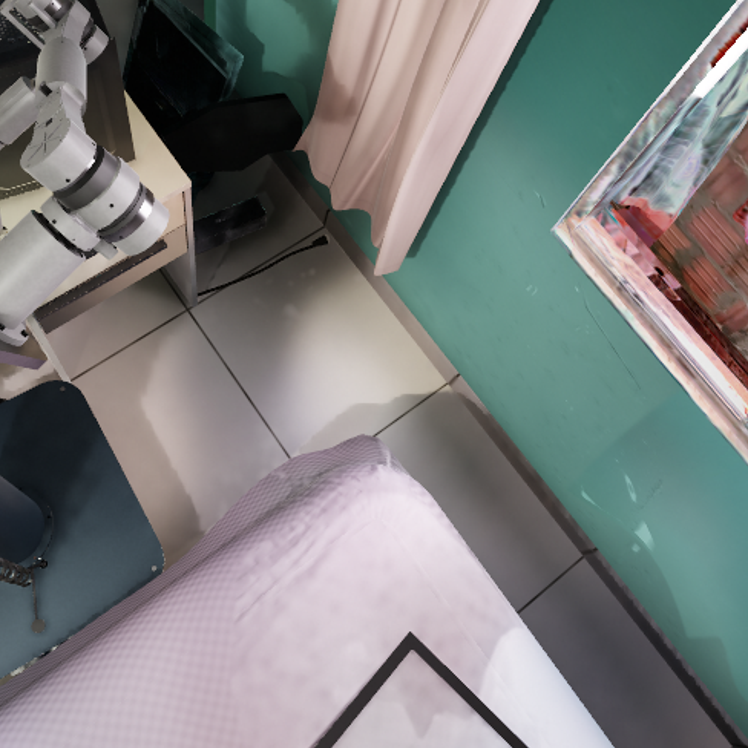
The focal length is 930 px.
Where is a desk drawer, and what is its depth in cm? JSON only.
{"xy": [103, 285], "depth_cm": 200.3}
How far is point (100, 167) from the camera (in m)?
1.022
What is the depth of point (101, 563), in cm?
200.7
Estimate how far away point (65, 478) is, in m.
2.059
